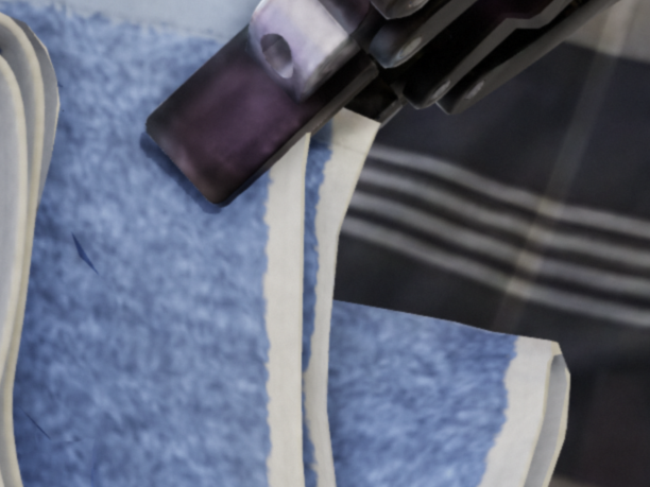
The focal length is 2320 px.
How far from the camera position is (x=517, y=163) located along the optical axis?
2.611ft

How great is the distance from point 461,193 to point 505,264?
0.029m

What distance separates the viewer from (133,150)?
416 mm

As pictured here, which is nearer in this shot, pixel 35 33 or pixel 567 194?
pixel 35 33

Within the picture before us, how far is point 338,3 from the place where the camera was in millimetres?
395

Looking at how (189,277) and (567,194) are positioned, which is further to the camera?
(567,194)

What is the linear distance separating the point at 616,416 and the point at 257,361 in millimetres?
375

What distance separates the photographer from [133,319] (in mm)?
409

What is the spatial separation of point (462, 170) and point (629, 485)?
0.123 m

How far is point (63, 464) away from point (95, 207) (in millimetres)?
46

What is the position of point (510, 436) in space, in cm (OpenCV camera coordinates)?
(3.2, 3.4, 40.4)

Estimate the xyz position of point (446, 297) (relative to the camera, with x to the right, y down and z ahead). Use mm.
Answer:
(41, 18, 775)

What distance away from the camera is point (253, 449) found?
1.311 feet

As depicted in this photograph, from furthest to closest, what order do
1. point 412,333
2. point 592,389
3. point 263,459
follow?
1. point 592,389
2. point 412,333
3. point 263,459

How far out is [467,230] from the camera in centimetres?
78.4

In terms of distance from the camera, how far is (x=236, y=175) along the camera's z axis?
16.01 inches

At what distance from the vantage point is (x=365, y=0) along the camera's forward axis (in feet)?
1.279

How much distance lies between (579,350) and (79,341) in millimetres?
381

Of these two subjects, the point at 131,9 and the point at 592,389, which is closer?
the point at 131,9

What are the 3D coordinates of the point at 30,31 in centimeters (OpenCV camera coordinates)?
(-5.2, -3.7, 40.6)

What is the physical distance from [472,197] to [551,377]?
0.365m

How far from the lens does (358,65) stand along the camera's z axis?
1.330 ft

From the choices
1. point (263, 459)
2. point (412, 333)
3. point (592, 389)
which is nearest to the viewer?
point (263, 459)
